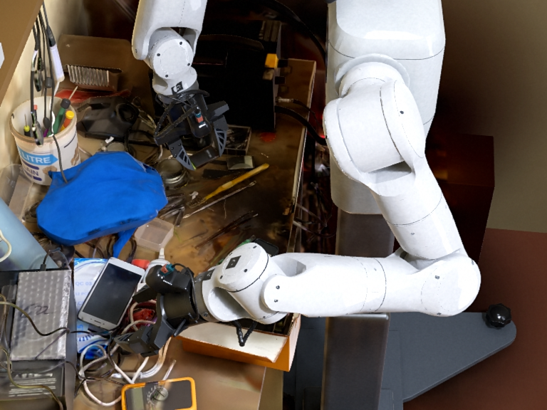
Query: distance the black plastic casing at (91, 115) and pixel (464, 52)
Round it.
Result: approx. 3 ft
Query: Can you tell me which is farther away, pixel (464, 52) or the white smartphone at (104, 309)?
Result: pixel (464, 52)
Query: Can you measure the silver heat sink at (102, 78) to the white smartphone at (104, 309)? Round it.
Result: approx. 2 ft
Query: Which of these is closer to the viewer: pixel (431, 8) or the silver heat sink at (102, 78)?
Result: pixel (431, 8)
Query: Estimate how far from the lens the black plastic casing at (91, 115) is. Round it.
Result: approx. 8 ft
